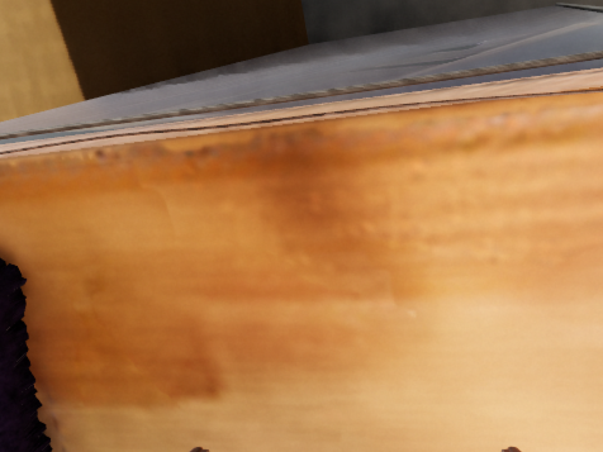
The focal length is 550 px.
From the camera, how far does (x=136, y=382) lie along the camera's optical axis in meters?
0.155

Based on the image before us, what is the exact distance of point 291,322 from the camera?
0.131 metres

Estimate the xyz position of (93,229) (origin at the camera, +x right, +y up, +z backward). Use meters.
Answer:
(-0.048, -0.002, -0.140)

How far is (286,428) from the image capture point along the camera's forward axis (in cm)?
14.4

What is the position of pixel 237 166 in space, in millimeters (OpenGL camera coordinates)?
(-12, 11, -121)

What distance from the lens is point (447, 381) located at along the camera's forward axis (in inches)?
4.86

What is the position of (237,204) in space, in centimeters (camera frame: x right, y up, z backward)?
(-1.3, 0.4, -12.4)

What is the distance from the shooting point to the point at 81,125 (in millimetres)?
158

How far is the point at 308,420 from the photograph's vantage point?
5.55 inches

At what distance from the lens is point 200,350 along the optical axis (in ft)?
0.470

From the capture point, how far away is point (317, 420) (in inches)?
5.51

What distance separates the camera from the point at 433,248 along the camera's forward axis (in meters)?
0.113
